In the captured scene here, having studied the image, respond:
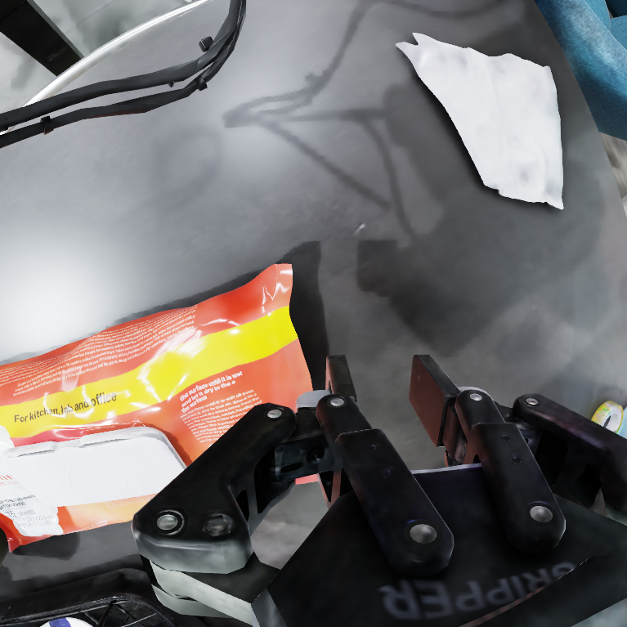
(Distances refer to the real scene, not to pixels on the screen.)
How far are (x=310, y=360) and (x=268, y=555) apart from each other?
0.599 feet

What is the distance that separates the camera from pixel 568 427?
101 millimetres

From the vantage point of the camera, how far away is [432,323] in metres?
0.29

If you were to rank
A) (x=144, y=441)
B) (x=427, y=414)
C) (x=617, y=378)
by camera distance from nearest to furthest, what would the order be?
(x=427, y=414)
(x=144, y=441)
(x=617, y=378)

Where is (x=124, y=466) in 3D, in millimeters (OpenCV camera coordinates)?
(-106, 86, 204)

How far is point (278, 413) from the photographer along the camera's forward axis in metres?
0.11

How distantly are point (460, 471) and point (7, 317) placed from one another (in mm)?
282

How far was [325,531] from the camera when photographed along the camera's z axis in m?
0.07

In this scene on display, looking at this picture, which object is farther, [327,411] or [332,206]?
[332,206]

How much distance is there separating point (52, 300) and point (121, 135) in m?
0.12

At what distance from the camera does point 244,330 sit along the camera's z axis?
0.21 metres

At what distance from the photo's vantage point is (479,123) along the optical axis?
0.821ft

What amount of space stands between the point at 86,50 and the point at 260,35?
105.4 centimetres

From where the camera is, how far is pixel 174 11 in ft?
0.88

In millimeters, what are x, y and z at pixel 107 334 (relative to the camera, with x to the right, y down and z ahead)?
(-120, 12, 220)

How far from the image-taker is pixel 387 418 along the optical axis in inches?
11.76

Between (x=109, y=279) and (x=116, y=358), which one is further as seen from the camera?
(x=109, y=279)
